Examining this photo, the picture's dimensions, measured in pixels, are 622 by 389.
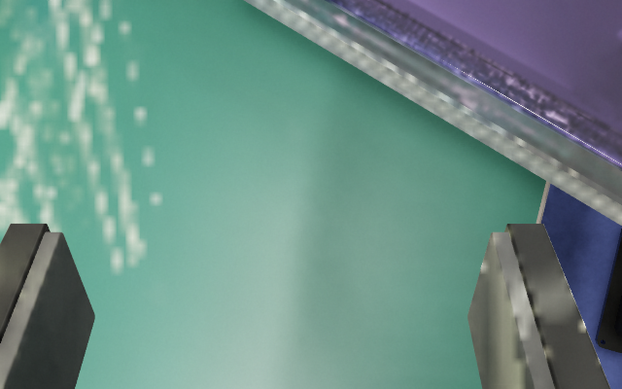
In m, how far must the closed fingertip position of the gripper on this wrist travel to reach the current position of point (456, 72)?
0.11

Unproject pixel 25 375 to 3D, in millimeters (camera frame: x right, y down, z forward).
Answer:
(-45, 29, 103)

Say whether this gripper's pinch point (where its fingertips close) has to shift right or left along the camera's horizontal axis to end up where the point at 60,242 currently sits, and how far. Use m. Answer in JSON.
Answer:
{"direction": "left", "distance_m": 0.039}

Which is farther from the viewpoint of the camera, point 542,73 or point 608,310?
point 608,310

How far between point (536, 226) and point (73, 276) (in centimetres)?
8.7

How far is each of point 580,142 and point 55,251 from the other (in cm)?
15.0

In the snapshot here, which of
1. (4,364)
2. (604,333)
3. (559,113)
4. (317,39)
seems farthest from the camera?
(604,333)

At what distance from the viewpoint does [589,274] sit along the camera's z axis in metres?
0.91

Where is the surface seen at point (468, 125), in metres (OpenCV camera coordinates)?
(0.054, -0.024, 0.224)

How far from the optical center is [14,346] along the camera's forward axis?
10.1 cm

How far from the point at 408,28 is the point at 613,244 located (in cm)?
81.3

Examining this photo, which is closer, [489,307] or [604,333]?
[489,307]

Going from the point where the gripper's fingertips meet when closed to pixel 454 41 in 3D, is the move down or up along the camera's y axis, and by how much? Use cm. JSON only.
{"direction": "up", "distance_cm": 6.4}

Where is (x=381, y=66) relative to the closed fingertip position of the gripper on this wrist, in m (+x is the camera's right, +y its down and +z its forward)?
(0.030, -0.059, 0.094)

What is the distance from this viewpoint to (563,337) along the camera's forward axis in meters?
0.10

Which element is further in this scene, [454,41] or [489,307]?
[454,41]

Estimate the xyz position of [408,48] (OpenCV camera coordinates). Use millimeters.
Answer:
(32, -47, 211)

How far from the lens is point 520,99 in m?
0.20

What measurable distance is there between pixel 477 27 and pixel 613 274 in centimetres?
79.8

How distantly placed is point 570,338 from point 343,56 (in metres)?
0.17

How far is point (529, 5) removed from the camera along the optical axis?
20.0cm

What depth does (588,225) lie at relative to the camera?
0.92 m

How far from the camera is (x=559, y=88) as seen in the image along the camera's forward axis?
19.6 cm

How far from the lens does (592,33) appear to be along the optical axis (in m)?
0.20

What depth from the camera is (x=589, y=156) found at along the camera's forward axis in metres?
0.20

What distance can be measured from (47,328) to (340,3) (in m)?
0.14

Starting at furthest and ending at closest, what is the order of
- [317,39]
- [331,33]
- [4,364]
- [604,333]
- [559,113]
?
[604,333]
[317,39]
[331,33]
[559,113]
[4,364]
